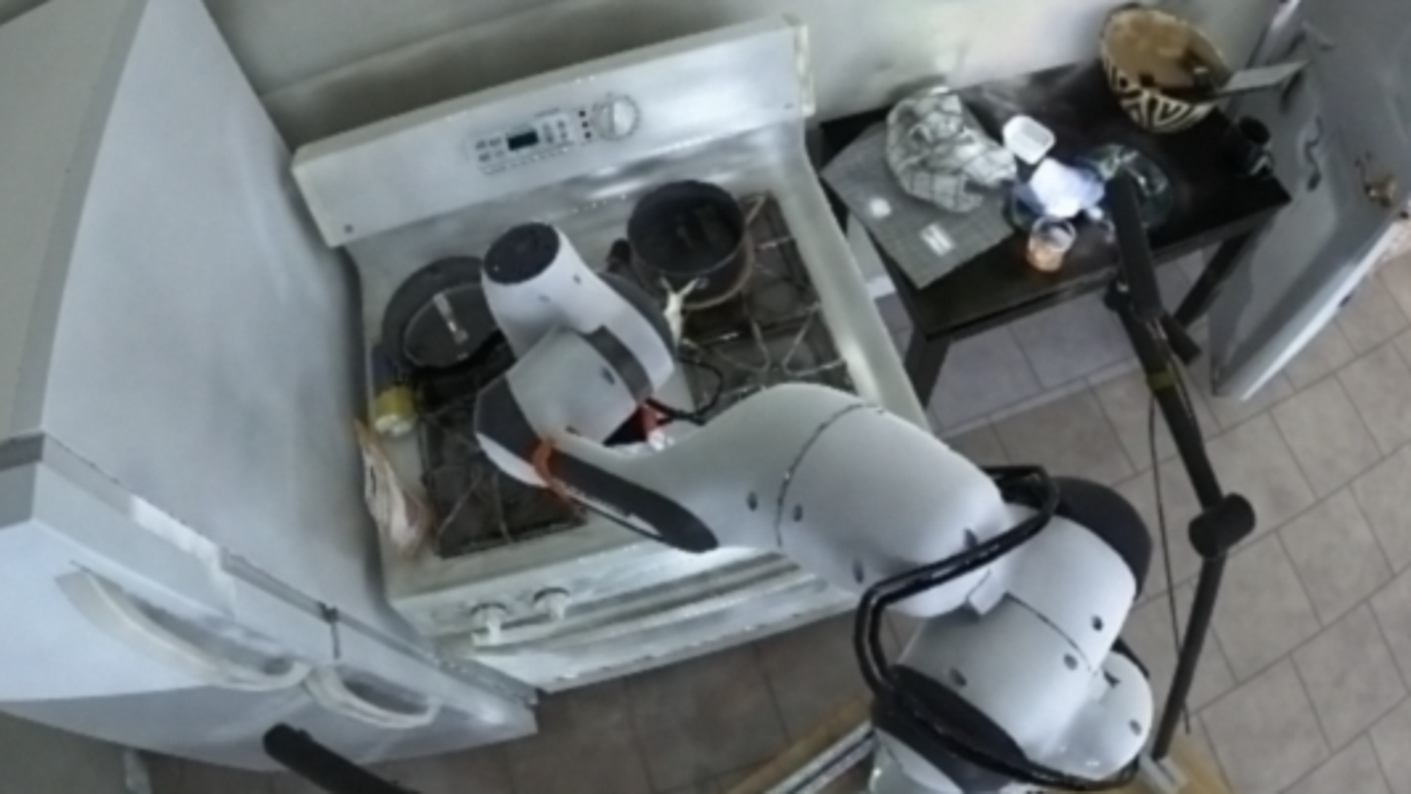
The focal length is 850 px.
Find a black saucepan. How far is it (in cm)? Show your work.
Pixel: (686, 239)
Opposite edges: (660, 185), (718, 295)
Apparent span = √((718 - 660)² + (295 - 185)²) = 124 px
Real span ≈ 18.2 cm
Distance from the camera = focal length × real span / apparent span = 850 × 18.2 / 124 = 124.8 cm
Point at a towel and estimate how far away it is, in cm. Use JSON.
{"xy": [946, 152], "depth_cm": 150.3}
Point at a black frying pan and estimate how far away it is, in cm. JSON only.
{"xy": [451, 276], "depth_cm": 124.3}
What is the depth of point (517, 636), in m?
1.199
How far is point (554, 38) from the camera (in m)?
1.327
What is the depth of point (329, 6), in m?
1.144
